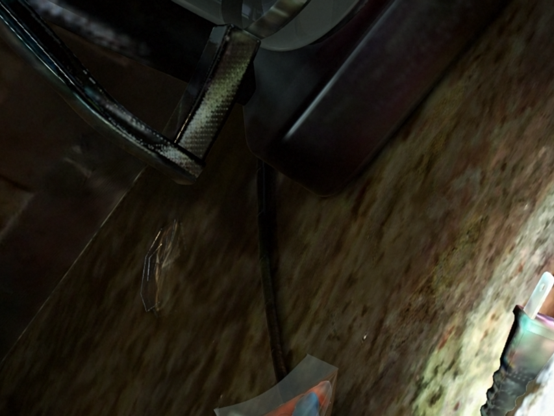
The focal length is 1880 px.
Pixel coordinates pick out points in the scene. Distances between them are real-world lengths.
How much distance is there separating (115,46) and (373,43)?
12.3cm

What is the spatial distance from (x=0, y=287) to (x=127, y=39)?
13.41 inches

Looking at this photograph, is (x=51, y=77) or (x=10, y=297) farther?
(x=10, y=297)

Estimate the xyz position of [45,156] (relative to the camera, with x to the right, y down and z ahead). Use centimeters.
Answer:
(-13.6, -3.0, 111.1)

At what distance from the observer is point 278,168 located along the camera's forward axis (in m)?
0.862

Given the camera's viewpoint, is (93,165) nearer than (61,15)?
No

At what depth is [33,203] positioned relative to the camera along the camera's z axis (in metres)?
1.127

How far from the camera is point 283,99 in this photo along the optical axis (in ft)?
2.815

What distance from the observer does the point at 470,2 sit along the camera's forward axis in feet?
2.635

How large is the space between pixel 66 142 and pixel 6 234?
74mm

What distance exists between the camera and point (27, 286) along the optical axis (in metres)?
1.159

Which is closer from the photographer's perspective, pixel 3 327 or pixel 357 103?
pixel 357 103

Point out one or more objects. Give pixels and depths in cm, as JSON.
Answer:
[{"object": "power cable", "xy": [523, 360], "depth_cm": 64.0}, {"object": "coffee equipment", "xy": [193, 142], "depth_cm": 82.6}]

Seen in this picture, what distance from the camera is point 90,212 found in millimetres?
1135

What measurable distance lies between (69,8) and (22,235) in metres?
0.321

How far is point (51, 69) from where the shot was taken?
80.1 cm

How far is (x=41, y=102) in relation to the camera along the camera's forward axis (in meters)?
1.092

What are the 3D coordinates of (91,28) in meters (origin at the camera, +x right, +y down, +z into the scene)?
(-0.084, -0.081, 0.848)
